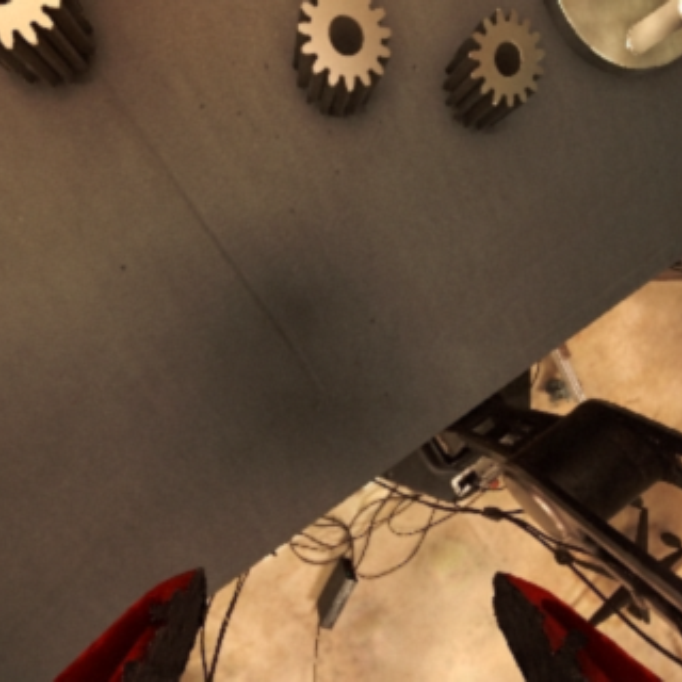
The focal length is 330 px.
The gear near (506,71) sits 0.237 m from the gripper's fingertips.
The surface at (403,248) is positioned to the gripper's right.
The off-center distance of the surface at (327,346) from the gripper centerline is 0.010 m to the left.
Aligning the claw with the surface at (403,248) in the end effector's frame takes 0.035 m to the right and 0.115 m up.
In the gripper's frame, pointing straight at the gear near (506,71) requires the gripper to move up.
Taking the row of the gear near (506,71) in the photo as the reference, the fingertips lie below it.
